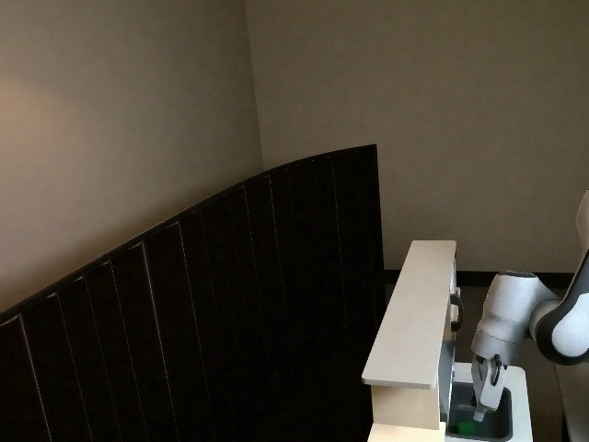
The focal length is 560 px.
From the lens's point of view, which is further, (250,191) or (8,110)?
(250,191)

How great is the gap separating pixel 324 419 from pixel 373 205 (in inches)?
43.48

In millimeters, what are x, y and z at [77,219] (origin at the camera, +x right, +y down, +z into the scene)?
(-799, -5, 2079)

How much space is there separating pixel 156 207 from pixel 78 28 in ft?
2.732

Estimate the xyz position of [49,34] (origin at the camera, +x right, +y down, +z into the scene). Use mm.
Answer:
(-848, -644, 1951)

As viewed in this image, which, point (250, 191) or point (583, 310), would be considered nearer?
point (583, 310)

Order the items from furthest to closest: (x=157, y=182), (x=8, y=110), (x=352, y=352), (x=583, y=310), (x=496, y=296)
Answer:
(x=352, y=352) > (x=157, y=182) > (x=8, y=110) > (x=496, y=296) > (x=583, y=310)

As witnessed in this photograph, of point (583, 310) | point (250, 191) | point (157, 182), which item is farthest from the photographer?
point (157, 182)

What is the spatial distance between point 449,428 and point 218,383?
871 mm

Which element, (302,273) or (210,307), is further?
(302,273)

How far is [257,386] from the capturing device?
238.5 cm

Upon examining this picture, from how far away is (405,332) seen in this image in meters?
1.054

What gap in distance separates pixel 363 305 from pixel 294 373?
529 mm

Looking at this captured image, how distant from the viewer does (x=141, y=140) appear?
2.466 m

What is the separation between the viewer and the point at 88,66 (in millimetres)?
2144

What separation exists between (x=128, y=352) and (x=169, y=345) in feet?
0.960

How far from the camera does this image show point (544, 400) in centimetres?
237.9

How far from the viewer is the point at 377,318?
10.159ft

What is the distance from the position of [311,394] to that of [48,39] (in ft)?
5.941

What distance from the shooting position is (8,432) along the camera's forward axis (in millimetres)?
1137

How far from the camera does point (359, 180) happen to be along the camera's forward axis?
9.253 feet

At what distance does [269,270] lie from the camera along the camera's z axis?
7.976ft

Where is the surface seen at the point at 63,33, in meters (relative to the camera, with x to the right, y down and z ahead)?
(-0.825, -0.670, 2.019)
